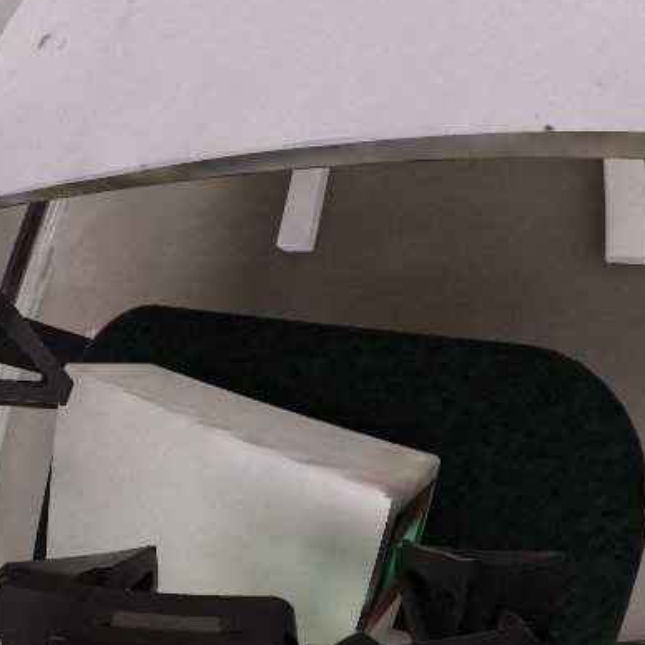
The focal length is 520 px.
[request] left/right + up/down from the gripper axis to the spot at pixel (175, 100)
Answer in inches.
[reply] Left: 2.1 inches, up: 8.1 inches
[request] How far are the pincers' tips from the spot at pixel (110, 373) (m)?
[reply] Approx. 0.151 metres
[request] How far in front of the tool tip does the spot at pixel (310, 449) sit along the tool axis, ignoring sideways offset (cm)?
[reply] Approx. 2.8 centimetres
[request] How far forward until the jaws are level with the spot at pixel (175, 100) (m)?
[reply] Approx. 0.095 metres
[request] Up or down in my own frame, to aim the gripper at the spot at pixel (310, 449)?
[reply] Up
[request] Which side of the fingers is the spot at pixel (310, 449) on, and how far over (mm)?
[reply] Right: 14 millimetres
